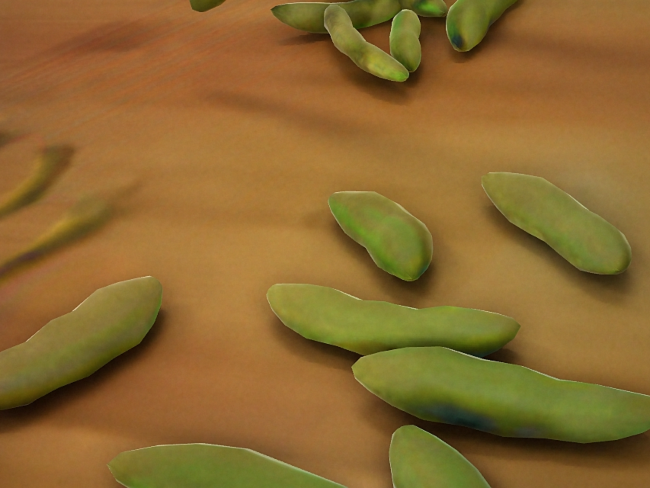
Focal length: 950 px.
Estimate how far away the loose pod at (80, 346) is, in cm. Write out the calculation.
Physical span ≈ 1.2 cm
Edges: (61, 316), (95, 370)
Span in the image = sqrt((95 - 61)^2 + (370 - 316)^2) = 64 px
Depth = focal length * physical span / span in the image = 950 * 1.2 / 64 = 17.8 cm
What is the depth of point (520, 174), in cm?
19.3
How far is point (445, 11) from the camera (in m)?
0.284
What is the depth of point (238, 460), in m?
0.137
